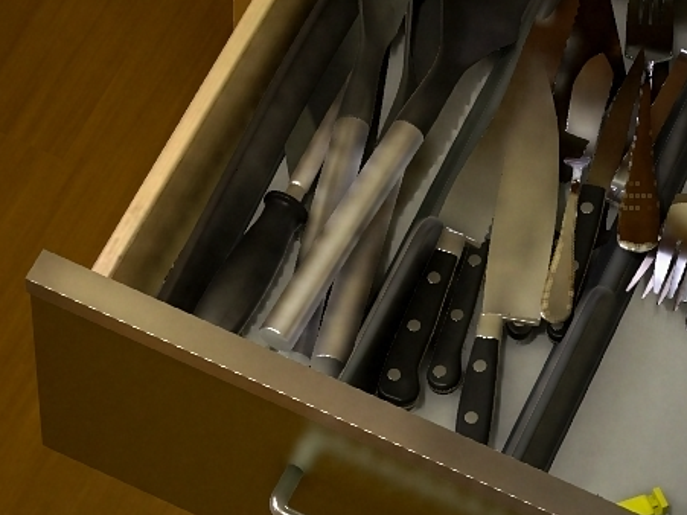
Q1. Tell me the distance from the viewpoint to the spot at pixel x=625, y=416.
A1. ~2.2 meters

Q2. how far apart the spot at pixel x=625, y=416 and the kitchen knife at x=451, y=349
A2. ~0.1 meters

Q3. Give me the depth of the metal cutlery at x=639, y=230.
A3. ~2.2 meters

